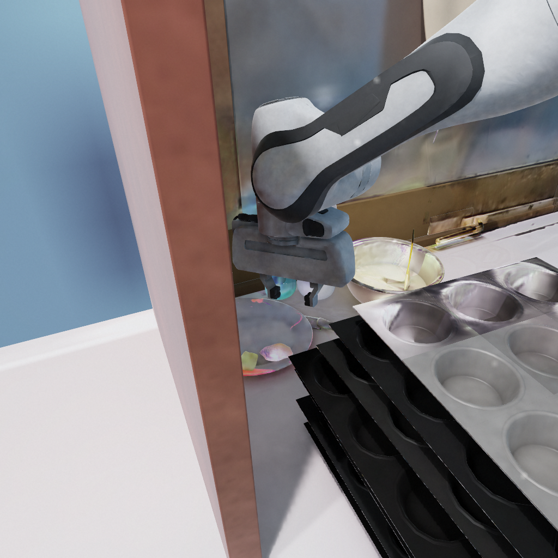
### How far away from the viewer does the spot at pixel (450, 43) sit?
33.3 cm.

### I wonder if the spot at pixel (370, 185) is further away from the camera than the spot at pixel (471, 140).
No.

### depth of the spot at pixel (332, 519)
52.7 cm.

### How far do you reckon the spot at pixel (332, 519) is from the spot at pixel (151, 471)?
25.3 cm.

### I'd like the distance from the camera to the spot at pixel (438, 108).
34.9 cm.

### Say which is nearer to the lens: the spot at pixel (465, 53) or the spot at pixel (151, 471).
The spot at pixel (465, 53).

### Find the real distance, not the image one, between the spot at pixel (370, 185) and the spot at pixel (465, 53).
21.4 cm.

